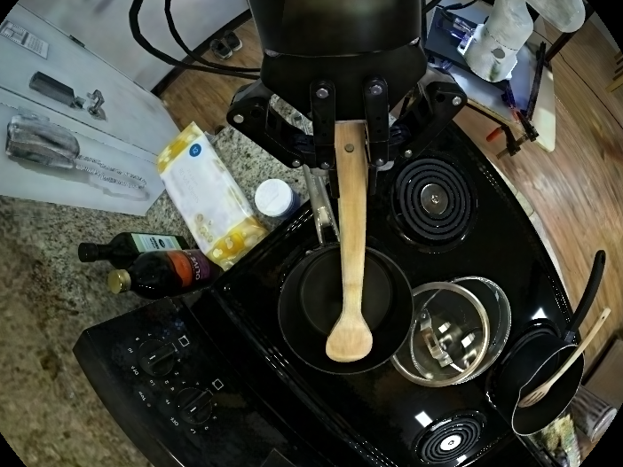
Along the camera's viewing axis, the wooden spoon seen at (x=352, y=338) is 27.5 cm out.
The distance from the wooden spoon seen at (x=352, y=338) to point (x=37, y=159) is 66.4 cm.
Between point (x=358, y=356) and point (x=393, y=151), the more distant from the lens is point (x=358, y=356).
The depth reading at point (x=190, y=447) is 18.2 cm.
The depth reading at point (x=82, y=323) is 23.5 cm.
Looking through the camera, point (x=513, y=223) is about 38.0 cm away.
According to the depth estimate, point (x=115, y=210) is 48.0 cm from the camera.
